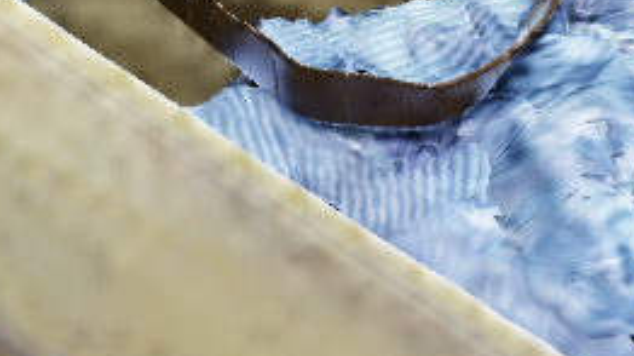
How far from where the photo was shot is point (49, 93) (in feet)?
1.04

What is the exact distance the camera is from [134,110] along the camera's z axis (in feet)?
1.06

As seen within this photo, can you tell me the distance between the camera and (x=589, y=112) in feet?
1.57

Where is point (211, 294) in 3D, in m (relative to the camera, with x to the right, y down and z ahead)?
(-0.030, 0.033, 0.307)

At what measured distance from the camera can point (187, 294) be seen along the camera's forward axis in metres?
0.31

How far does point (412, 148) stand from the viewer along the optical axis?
50.2 centimetres

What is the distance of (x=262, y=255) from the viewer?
312 mm

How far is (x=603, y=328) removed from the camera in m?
0.47

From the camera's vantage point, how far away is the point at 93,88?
1.055ft

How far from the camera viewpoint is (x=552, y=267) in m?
0.47
